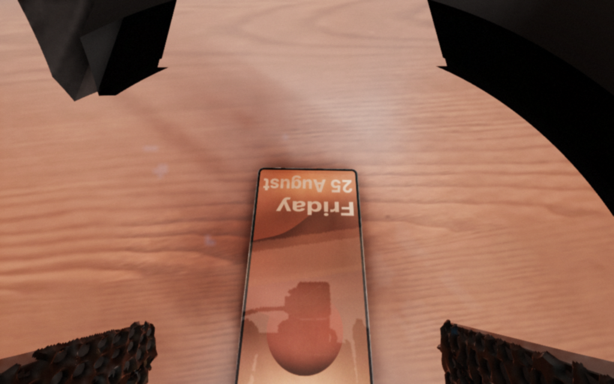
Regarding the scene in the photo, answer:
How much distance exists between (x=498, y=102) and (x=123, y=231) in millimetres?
337

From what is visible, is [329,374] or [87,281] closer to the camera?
[329,374]

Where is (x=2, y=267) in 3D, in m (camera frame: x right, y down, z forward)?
(-0.211, 0.052, 0.180)

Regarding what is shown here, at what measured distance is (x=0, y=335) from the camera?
0.163 metres

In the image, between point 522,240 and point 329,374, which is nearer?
point 329,374

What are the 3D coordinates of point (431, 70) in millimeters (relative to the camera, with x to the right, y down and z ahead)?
(124, -121, 260)

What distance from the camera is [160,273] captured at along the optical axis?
0.586 feet

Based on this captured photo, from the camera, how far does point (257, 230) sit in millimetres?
181

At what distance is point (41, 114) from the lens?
23.5 cm

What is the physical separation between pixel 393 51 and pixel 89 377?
1.038ft

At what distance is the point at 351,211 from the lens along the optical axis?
0.615 ft

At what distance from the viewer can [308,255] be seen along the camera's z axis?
0.174m

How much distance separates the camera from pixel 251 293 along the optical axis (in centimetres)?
16.4

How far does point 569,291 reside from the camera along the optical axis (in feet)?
0.573

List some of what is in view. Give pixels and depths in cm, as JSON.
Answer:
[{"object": "thin rectangular slab", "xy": [322, 341], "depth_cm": 15.2}]

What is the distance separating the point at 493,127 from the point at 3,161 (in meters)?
0.417

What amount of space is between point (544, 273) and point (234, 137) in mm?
253

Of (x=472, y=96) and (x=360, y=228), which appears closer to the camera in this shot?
(x=360, y=228)
